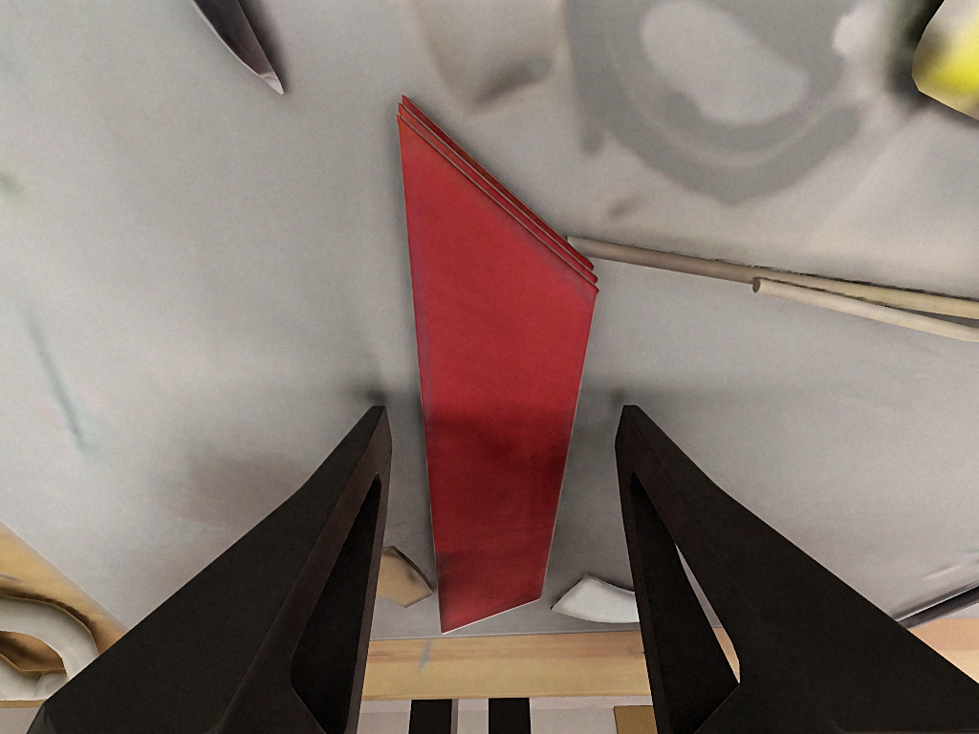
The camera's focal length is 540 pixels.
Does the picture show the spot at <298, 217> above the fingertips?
yes
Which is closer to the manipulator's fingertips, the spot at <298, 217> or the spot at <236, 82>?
the spot at <298, 217>
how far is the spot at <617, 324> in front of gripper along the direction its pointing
0.7 centimetres
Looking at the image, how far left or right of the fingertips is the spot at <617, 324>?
right by 2.4 centimetres
